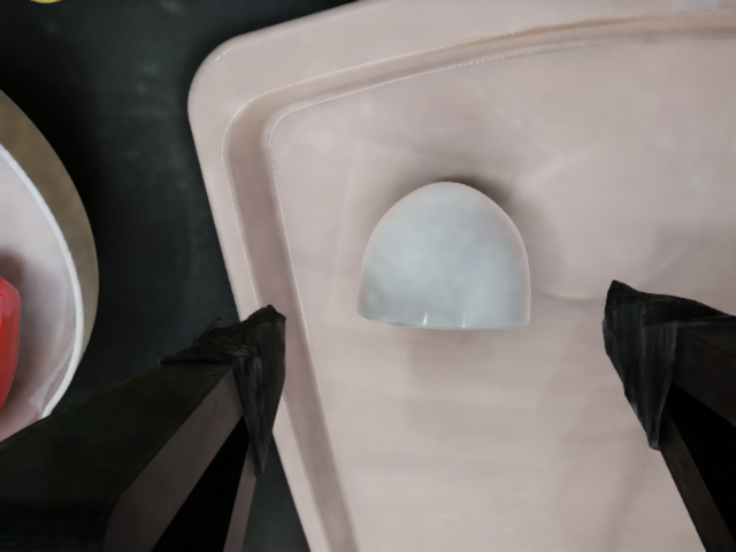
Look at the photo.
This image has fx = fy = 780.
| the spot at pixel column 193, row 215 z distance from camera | 7.5 inches |
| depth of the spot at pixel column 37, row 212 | 7.3 inches |
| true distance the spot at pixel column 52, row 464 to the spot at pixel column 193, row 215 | 4.5 inches |
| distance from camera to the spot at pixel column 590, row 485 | 9.3 inches |
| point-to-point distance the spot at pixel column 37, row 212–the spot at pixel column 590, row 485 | 6.8 inches |
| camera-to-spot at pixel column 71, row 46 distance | 6.6 inches |
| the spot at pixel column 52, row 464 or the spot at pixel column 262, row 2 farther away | The spot at pixel column 262, row 2 |
